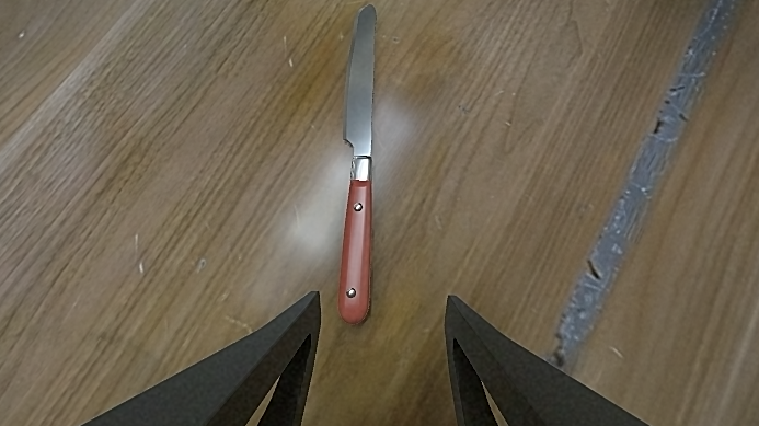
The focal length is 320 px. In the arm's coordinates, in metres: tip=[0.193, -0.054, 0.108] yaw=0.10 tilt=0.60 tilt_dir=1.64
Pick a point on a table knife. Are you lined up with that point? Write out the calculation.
Table knife: at (349, 277)
Spot straight below the gripper: (380, 291)
Offset right in the picture ≈ -0.018 m
Offset up in the picture ≈ 0.008 m
Picture right, in the arm's axes = (cos(yaw), sin(yaw)) = (cos(0.10), sin(0.10)) = (0.995, 0.100)
Picture up, in the arm's axes = (-sin(yaw), cos(yaw)) = (-0.100, 0.995)
Move = offset right * picture right + offset up * picture up = -0.018 * (0.995, 0.100) + 0.008 * (-0.100, 0.995) = (-0.019, 0.006) m
Goal = tip + move = (0.193, -0.054) + (-0.019, 0.006) = (0.174, -0.048) m
Length of the move = sqrt((-0.019)^2 + 0.006^2) = 0.01992 m
Lined up (within 0.02 m)? 0.01992 < 0.02, so yes
